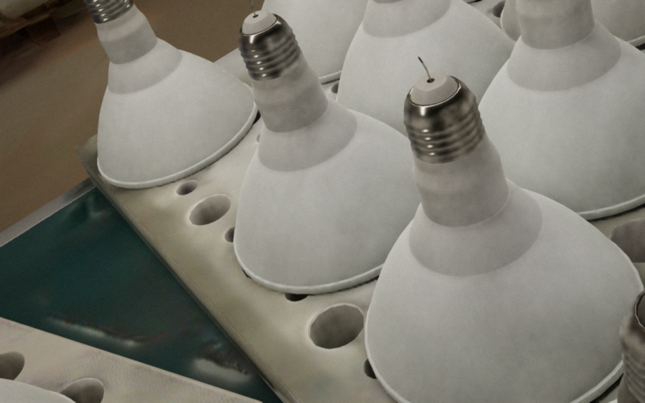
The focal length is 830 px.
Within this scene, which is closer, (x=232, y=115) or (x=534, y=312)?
(x=534, y=312)

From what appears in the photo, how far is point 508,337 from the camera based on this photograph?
1.008 feet

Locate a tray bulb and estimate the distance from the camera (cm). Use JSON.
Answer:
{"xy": [150, 126], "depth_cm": 52.7}

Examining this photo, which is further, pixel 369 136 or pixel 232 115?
pixel 232 115

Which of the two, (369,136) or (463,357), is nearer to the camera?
(463,357)

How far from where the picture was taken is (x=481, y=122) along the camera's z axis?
298 millimetres

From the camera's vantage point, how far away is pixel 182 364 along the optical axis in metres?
0.454

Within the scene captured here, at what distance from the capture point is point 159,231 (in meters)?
0.495

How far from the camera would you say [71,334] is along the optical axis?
50.2 cm

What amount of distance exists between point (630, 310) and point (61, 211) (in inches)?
19.71

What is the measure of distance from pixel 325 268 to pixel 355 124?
0.073 m

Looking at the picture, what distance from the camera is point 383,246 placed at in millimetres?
401

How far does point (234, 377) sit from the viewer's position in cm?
43.5

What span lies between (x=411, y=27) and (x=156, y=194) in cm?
19.1

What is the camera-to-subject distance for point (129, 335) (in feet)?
1.593

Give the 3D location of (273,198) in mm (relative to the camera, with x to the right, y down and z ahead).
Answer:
(-24, -1, 408)

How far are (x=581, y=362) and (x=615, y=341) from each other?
0.017 meters

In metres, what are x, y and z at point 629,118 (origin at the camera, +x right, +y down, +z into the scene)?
(0.139, -0.038, 0.377)
